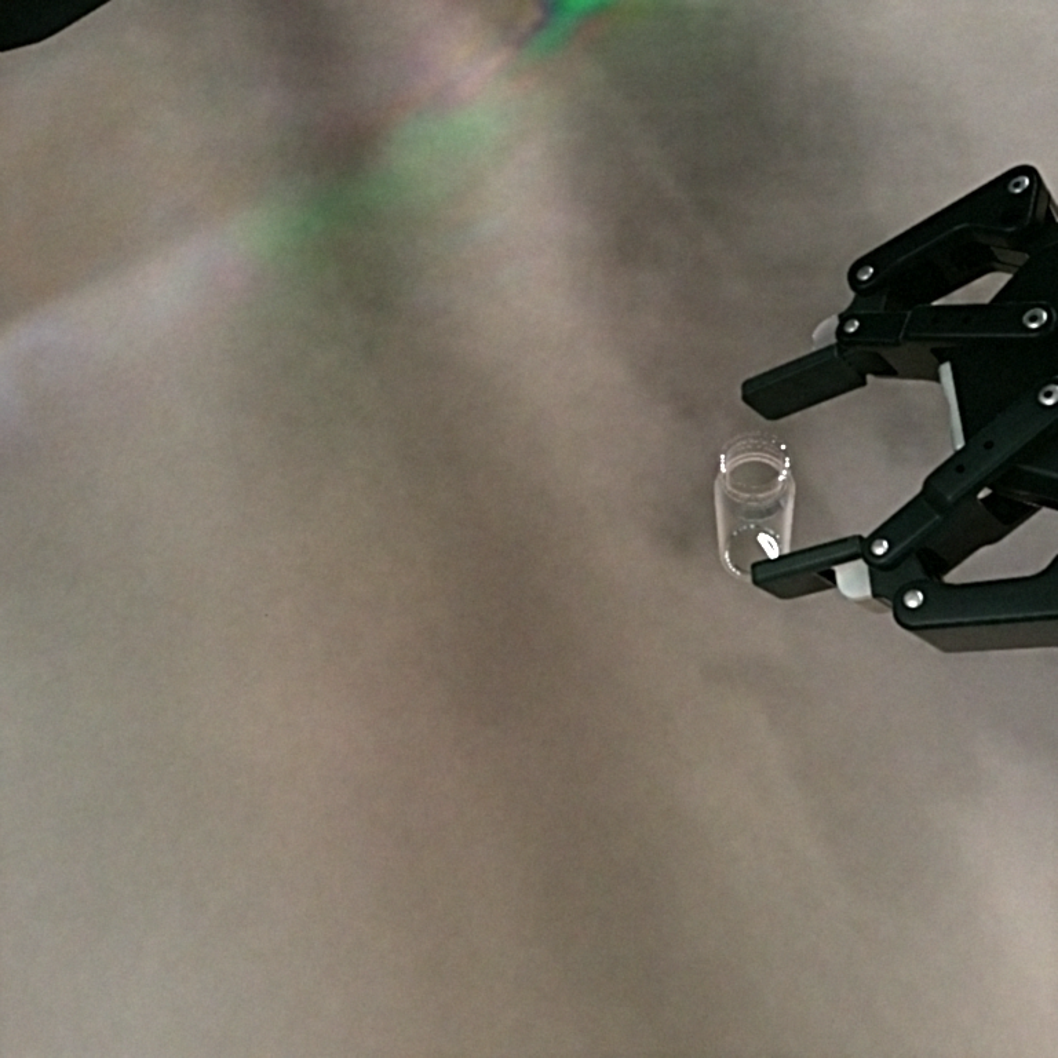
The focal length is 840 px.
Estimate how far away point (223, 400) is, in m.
0.444
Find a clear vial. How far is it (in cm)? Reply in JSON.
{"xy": [756, 515], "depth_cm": 28.3}
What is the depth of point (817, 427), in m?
0.357
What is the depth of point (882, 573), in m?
0.242
